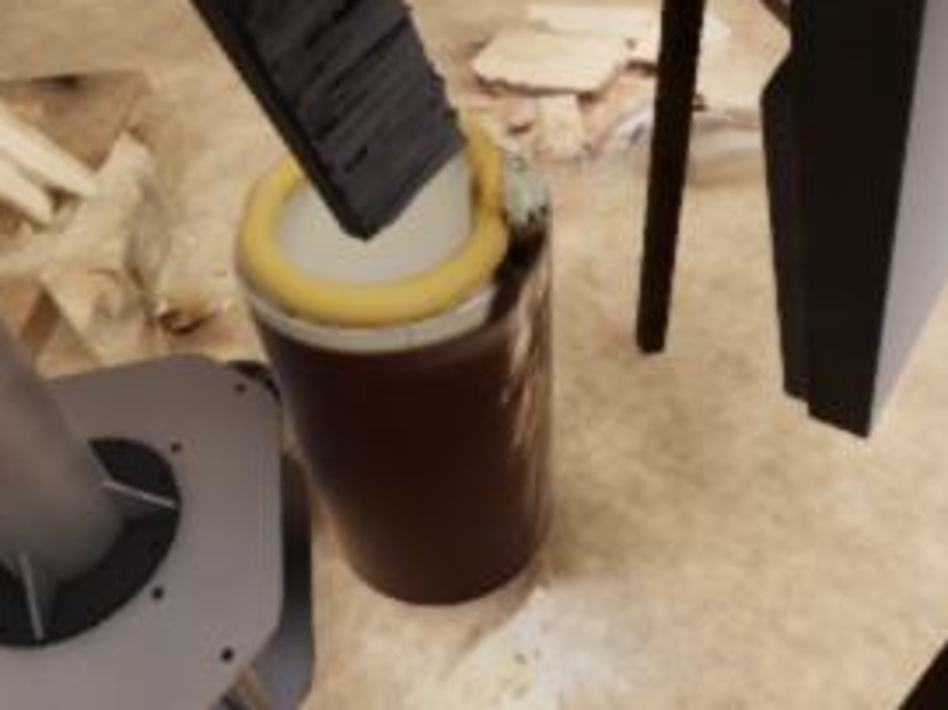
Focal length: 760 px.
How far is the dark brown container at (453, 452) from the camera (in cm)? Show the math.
Actual size ≈ 31.8 cm
Edge pixels: (298, 437), (552, 349)
Size in pixels = √((552 − 298)² + (437 − 349)²) = 269 px
Distance from the camera = focal length × actual size / size in pixels = 760 × 31.8 / 269 = 89.8 cm
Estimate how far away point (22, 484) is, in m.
0.710
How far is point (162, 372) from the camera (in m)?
1.035
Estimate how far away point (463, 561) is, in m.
0.996
